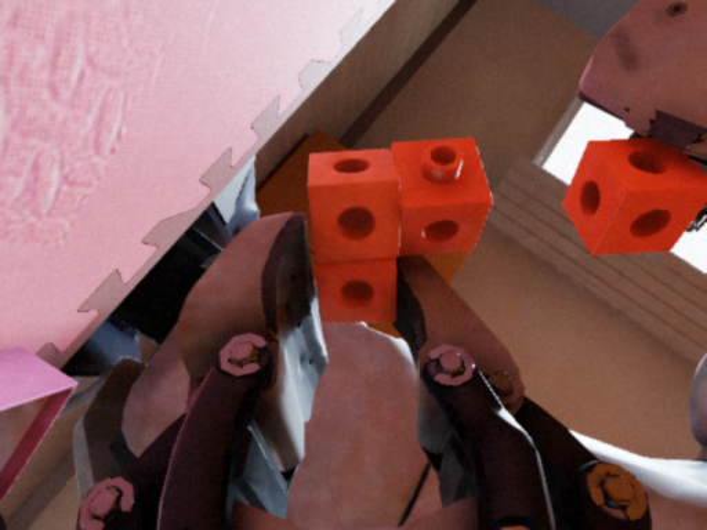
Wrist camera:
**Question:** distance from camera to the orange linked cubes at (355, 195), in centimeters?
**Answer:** I'd estimate 9.4 cm.

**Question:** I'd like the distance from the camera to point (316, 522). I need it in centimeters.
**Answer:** The depth is 26.8 cm.

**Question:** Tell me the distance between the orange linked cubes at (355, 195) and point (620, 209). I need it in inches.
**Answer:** It's about 2.3 in.

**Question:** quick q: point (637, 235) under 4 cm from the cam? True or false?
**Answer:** False.

